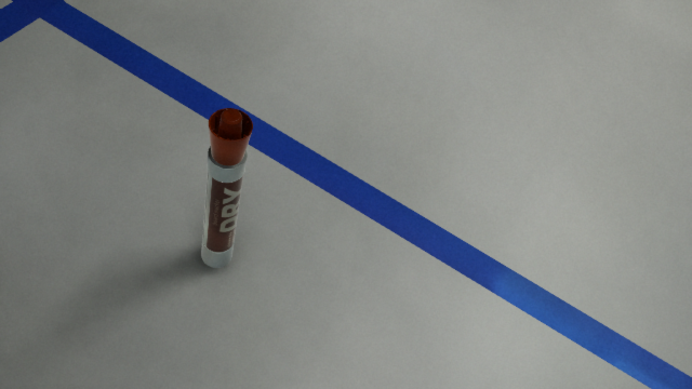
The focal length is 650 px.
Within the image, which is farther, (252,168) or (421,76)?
(421,76)

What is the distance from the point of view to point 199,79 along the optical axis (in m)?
0.45

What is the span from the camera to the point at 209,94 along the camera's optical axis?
0.45 metres

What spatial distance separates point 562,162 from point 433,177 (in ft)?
0.36

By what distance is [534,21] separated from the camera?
581 mm

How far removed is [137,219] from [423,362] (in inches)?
7.24

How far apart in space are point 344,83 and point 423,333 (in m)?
0.20

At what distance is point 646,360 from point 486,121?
0.652 feet

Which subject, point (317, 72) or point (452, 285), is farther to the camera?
point (317, 72)

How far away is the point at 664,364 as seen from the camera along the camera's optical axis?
40.1cm

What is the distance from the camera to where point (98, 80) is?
16.98 inches

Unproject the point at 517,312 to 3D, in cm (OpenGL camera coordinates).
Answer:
(10.6, -7.3, -40.0)

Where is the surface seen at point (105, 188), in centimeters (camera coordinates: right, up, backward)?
(-14.3, 0.4, -38.5)

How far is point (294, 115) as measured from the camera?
452mm

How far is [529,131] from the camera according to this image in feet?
1.63

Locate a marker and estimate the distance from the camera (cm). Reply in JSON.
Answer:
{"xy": [226, 216], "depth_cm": 32.9}

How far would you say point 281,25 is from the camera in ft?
1.65

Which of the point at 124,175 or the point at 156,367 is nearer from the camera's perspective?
the point at 156,367
